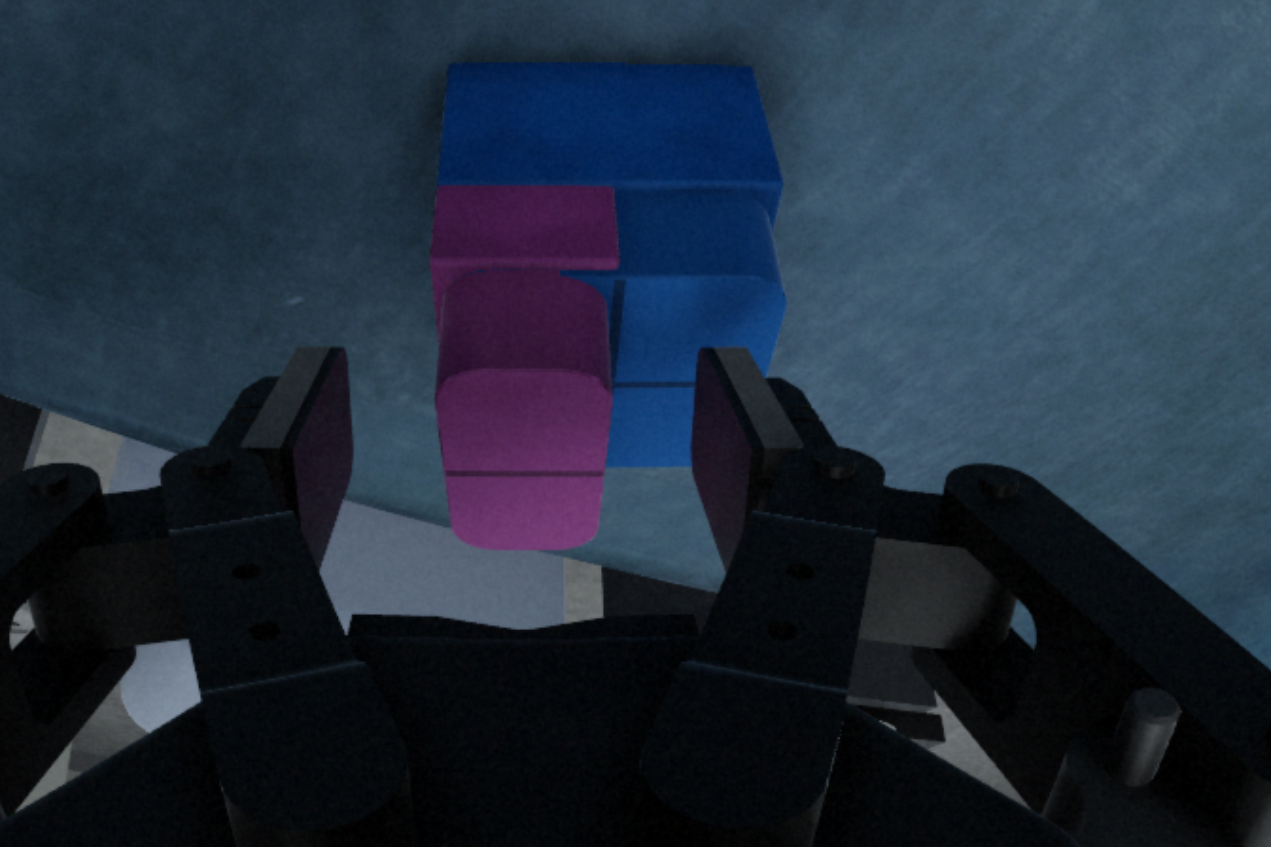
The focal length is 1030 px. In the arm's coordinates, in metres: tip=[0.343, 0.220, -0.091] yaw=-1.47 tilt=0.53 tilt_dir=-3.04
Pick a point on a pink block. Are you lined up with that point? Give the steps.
Pink block: pixel (505, 464)
Going straight down, the gripper lands at: (522, 388)
Gap right in the picture ≈ -0.002 m
Gap up in the picture ≈ -0.022 m
Picture right, in the arm's axes = (cos(yaw), sin(yaw)) = (cos(-1.47), sin(-1.47)) = (0.101, -0.995)
Picture up, in the arm's axes = (-sin(yaw), cos(yaw)) = (0.995, 0.101)
Move = gap right × picture right + gap up × picture up = -0.002 × (0.101, -0.995) + (-0.022) × (0.995, 0.101) = (-0.022, 0.000) m
Target = tip + move = (0.343, 0.220) + (-0.022, 0.000) = (0.321, 0.220) m
Length of the move = √((-0.022)² + 0.000²) = 0.022 m
Lined up (within 0.02 m)? 0.022 ≥ 0.02, so no
